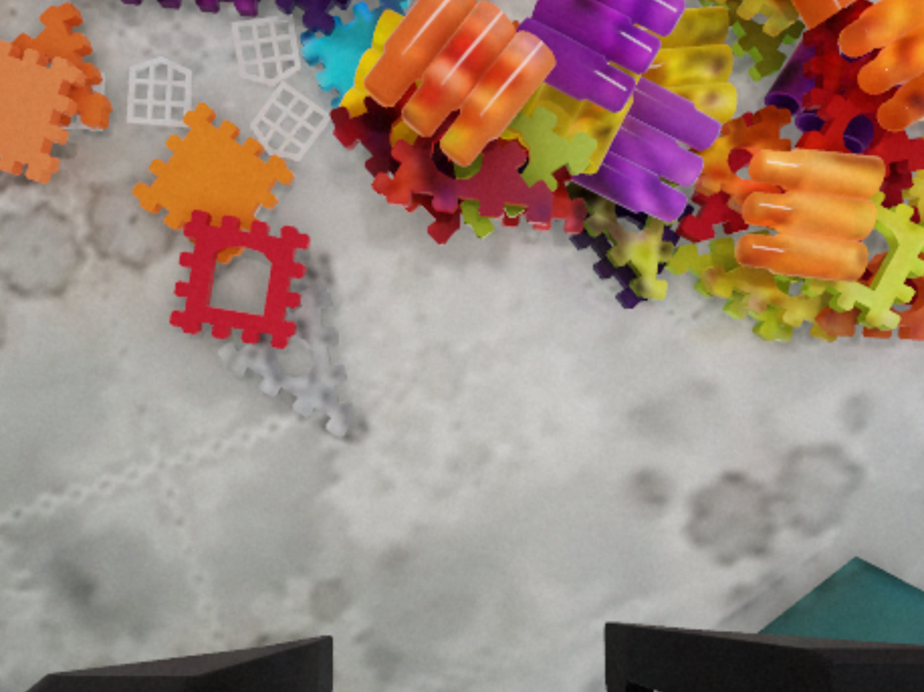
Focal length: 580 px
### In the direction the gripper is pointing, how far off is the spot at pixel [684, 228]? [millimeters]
88 millimeters forward.

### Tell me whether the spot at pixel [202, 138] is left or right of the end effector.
From what I can see, left.

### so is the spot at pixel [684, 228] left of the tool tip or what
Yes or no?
No.

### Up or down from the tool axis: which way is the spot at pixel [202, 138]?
For pointing at the spot at pixel [202, 138], the required vertical shift in the end effector's frame is up.

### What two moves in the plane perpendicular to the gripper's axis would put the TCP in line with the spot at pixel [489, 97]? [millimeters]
The gripper should go 8 millimeters right and 144 millimeters up.

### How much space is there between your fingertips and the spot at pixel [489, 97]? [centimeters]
The spot at pixel [489, 97] is 14.7 centimeters away.

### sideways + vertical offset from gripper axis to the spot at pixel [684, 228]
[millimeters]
The sideways and vertical offset from the gripper's axis to the spot at pixel [684, 228] is 89 millimeters right and 118 millimeters up.

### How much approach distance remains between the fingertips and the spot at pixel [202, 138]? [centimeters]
I'd say 8.1 centimeters.

